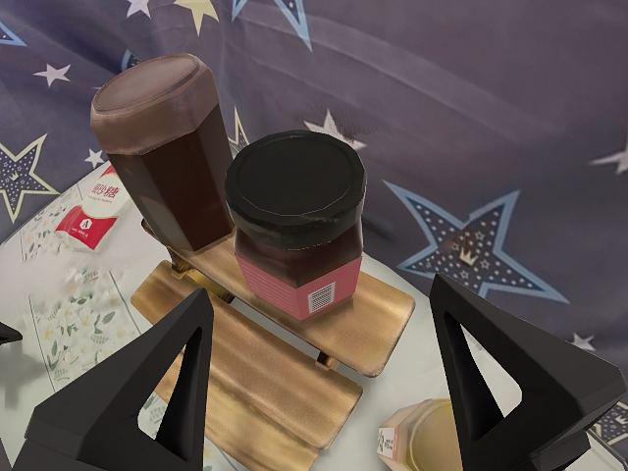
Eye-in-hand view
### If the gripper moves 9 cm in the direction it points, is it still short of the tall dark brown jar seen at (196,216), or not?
no

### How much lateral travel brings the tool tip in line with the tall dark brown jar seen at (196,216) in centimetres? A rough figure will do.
left: 7 cm

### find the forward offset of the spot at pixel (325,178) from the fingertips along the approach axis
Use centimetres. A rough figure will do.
about 3 cm

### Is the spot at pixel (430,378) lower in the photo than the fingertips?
yes

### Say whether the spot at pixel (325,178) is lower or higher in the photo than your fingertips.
higher

